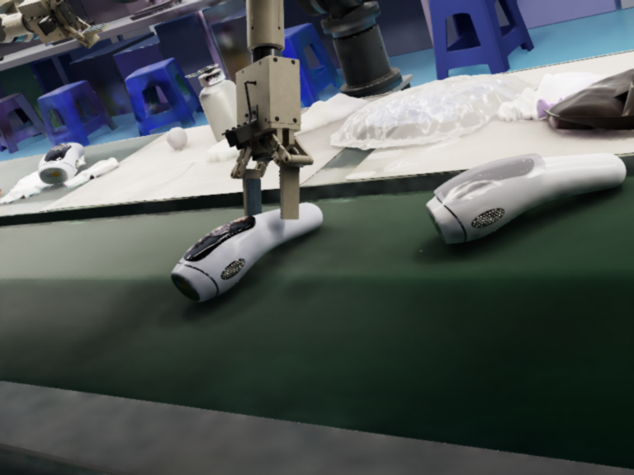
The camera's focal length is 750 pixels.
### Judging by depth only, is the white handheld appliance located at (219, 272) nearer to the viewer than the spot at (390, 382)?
No

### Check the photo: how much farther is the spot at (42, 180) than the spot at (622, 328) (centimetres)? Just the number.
91.6

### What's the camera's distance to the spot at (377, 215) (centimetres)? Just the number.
86.7

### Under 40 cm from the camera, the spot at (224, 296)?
No

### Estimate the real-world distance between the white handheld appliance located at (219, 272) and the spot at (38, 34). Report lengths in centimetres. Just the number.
91.6

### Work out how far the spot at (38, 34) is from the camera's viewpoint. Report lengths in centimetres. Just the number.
145.6

